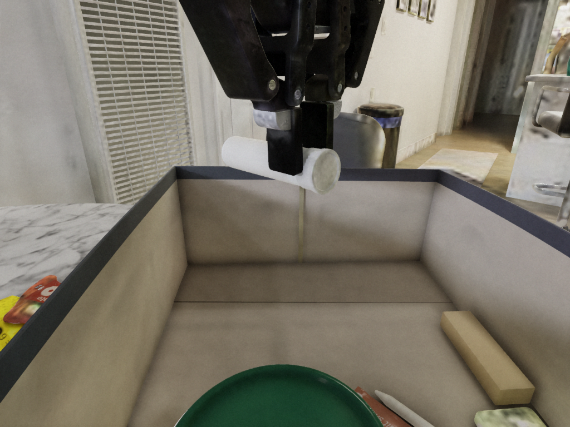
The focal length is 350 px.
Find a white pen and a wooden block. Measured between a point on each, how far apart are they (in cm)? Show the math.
White pen: at (389, 401), depth ~ 22.5 cm
Wooden block: at (500, 367), depth ~ 24.0 cm
Offset across the image ~ 8.2 cm
Depth offset = 24.0 - 22.5 = 1.5 cm
Total distance = sqrt(offset across the image**2 + depth offset**2) = sqrt(8.2**2 + 1.5**2) = 8.3 cm
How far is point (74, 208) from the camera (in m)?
0.548
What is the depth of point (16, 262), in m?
0.398
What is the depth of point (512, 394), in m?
0.226
